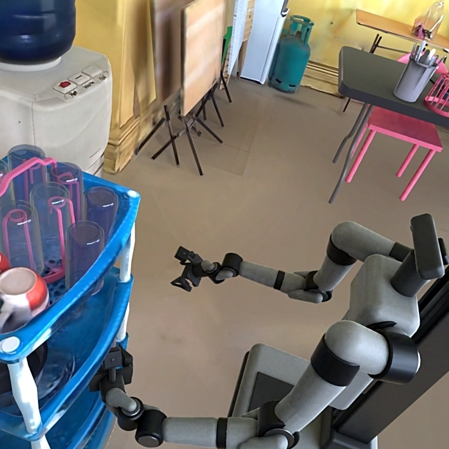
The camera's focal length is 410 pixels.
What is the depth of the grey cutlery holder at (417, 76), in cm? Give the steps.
True size ≈ 12.6 cm
Edges: (402, 73), (426, 84)
Size in the image = √((426 − 402)² + (84 − 73)²) = 26 px
Distance from the camera = focal length × true size / size in the image = 410 × 12.6 / 26 = 198.7 cm
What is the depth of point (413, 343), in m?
0.794
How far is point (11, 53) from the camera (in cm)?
84.3
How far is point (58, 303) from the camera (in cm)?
61.1
